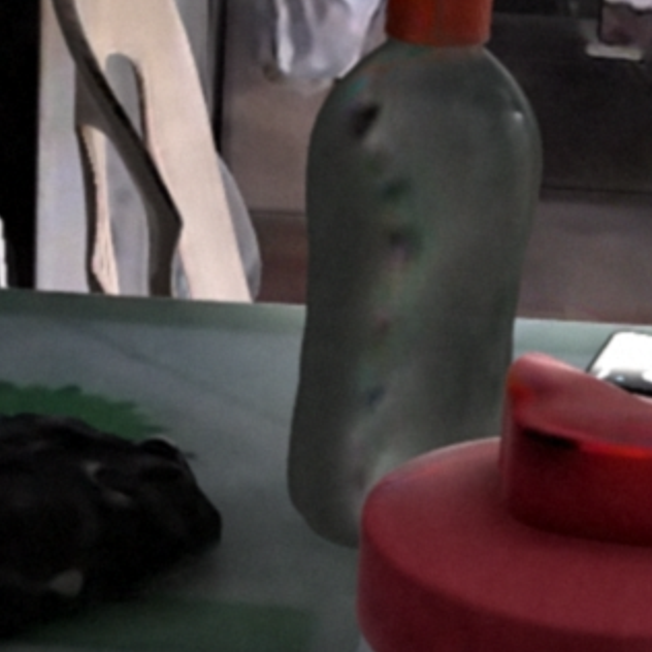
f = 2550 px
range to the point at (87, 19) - 134.5 centimetres
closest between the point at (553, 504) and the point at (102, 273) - the point at (553, 504)
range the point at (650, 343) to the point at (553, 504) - 82.7 centimetres
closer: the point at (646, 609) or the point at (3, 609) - the point at (646, 609)
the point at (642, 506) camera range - 37.3 centimetres
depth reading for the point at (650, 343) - 119.6 centimetres
